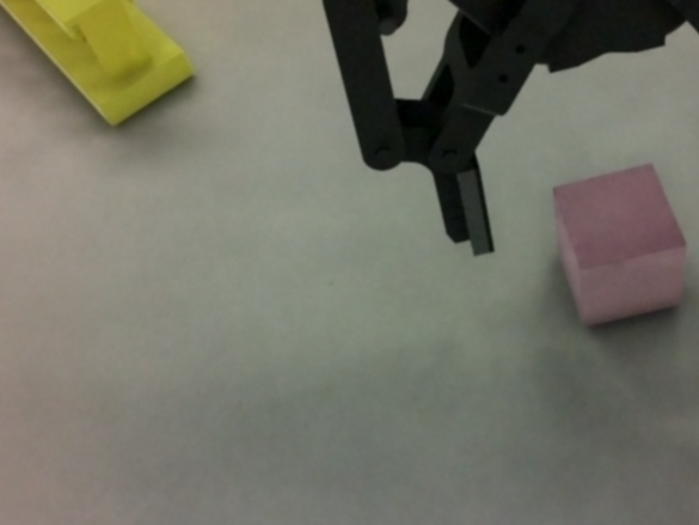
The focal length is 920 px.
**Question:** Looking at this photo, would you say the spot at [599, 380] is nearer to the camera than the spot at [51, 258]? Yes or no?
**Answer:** yes

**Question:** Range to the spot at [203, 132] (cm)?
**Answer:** Its depth is about 40.5 centimeters.

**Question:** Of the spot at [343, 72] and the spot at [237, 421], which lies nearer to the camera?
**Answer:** I'd say the spot at [343, 72].

